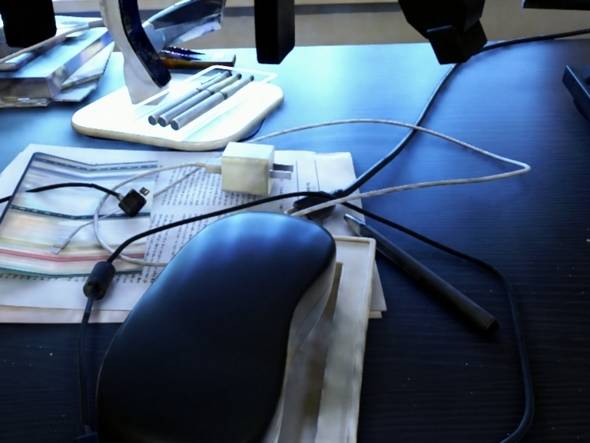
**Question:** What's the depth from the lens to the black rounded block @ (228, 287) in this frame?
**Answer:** 26.7 cm

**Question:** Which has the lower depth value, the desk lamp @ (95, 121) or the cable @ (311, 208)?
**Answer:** the cable

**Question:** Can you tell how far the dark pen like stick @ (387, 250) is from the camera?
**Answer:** 38.4 cm

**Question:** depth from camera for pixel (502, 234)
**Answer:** 41.4 cm

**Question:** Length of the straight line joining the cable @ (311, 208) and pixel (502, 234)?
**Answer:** 12.9 cm

